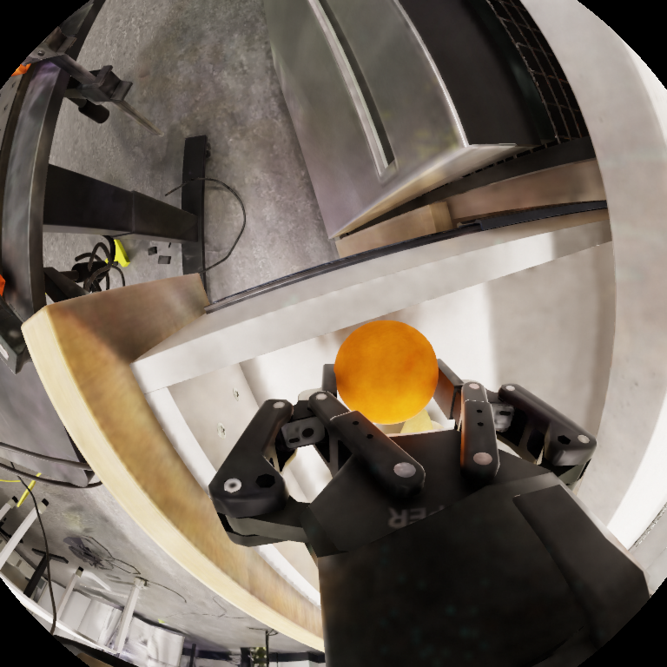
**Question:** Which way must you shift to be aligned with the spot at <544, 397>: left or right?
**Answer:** right

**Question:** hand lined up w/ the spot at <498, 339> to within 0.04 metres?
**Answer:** No.

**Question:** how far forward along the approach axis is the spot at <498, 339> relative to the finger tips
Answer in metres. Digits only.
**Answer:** 0.039

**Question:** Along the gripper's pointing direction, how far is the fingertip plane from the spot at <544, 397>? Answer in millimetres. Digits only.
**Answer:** 44

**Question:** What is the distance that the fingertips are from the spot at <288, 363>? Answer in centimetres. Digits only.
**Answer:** 6.4

